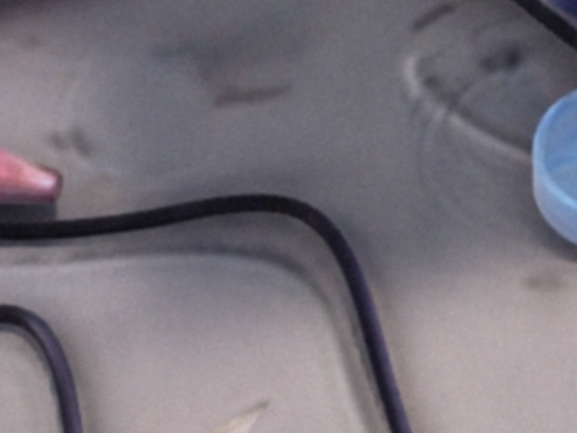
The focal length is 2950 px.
How far away does the black power cord located at (x=208, y=210) sit from the point where this was shot?
[A] 0.52 metres
[B] 0.25 metres
A
Estimate how far from the lens the surface at (x=166, y=206) is.
[A] 2.00 metres
[B] 0.52 metres
[C] 1.02 metres
[D] 0.27 metres
B
So how far away from us is the surface at (x=54, y=237) in this picture?
[A] 0.52 metres
[B] 0.98 metres
A
For the log: distance between the surface at (x=576, y=166) and the black power cord located at (x=208, y=210)?
[A] 0.23 metres
[B] 0.42 metres
[C] 0.07 metres
[D] 0.12 metres
C
distance from camera to the surface at (x=576, y=166)?
[A] 0.86 metres
[B] 0.52 metres
B
